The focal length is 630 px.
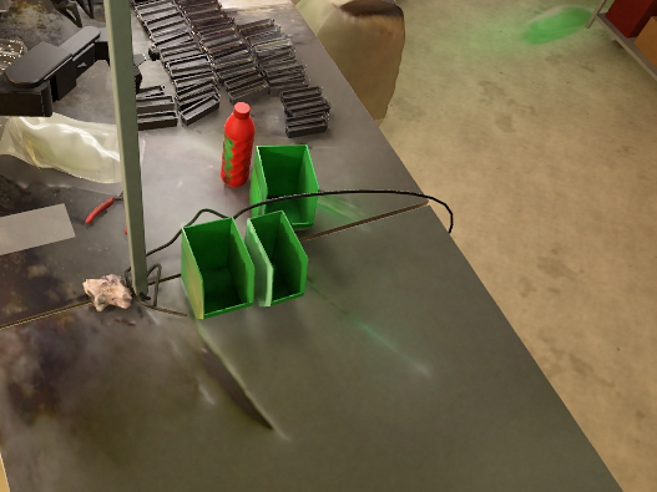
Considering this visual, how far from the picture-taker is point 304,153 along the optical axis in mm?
1645

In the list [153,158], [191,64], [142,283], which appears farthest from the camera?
[191,64]

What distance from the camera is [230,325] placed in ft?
4.97

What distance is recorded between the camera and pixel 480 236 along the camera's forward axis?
125.21 inches

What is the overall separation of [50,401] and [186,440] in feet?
0.97

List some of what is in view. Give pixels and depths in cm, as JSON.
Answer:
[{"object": "green bin", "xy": [282, 246], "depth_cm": 154.9}]

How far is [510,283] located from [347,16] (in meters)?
1.44

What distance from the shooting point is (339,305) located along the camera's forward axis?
1607 mm

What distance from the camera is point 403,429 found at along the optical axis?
57.02 inches

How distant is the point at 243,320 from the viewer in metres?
1.53

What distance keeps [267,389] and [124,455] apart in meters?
0.33

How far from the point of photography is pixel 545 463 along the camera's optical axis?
146.7 cm

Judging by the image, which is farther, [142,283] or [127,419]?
[142,283]

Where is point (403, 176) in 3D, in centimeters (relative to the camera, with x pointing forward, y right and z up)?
(191.8, 22.6, 21.1)

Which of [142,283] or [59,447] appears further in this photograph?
[142,283]

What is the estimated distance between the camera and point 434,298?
66.13 inches

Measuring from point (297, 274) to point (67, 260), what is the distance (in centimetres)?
55.2

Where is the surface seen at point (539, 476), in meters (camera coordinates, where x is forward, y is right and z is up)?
(1.446, 0.489, -0.535)
